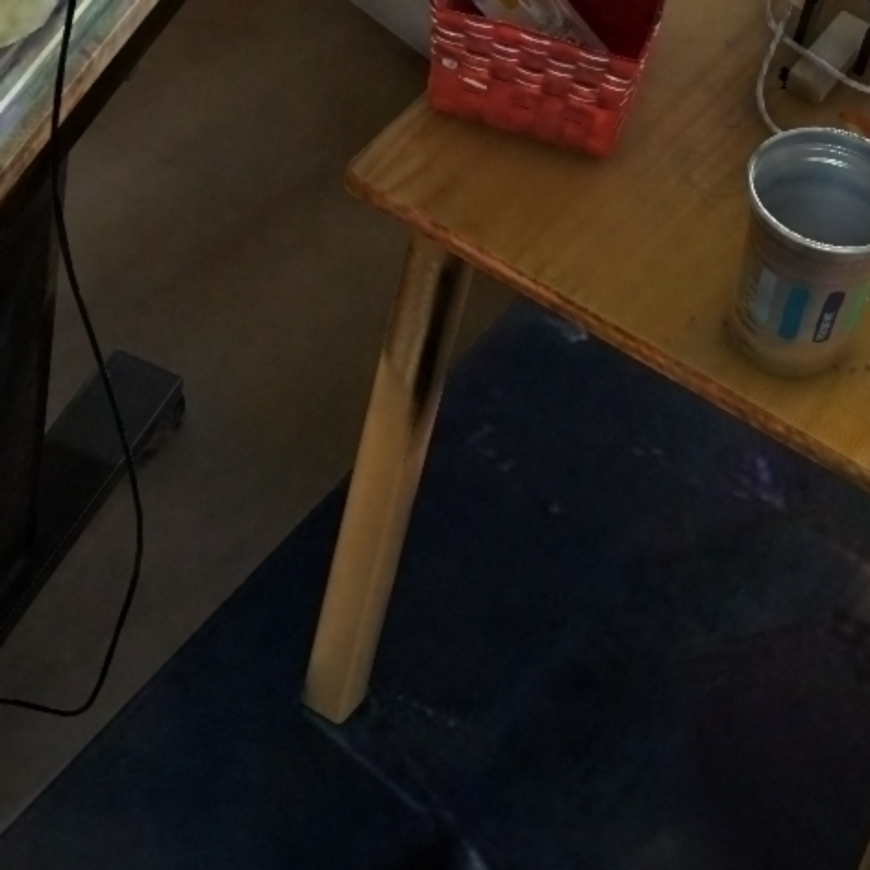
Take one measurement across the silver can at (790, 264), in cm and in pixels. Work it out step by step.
Real span ≈ 14.4 cm
Endpoints: (741, 353), (861, 137)
Span in the image = √((861 - 741)² + (353 - 137)²) = 247 px
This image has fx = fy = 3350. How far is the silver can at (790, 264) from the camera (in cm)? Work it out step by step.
Distance from the camera = focal length · real span / span in the image = 3350 · 14.4 / 247 = 195.3 cm
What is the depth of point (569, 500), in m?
2.562
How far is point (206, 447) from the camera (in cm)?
304.5
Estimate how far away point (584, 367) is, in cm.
265.6
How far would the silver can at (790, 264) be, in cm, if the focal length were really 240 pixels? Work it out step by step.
Distance from the camera = focal length · real span / span in the image = 240 · 14.4 / 247 = 14.0 cm
